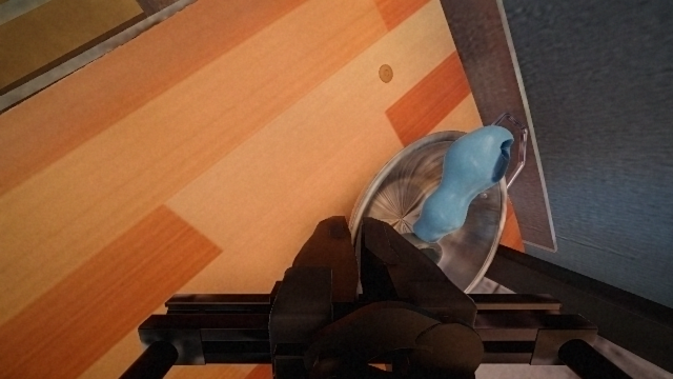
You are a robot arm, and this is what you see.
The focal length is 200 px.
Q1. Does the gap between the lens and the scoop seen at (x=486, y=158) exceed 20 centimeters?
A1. no

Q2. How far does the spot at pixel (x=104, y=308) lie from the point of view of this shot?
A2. 7.7 centimeters

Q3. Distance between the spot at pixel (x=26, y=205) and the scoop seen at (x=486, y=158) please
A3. 15.8 centimeters

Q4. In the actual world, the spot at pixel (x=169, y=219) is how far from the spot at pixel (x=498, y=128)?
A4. 13.3 centimeters

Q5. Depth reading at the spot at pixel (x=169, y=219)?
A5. 8.0 centimeters

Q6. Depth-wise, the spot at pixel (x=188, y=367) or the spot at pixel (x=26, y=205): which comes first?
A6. the spot at pixel (x=26, y=205)

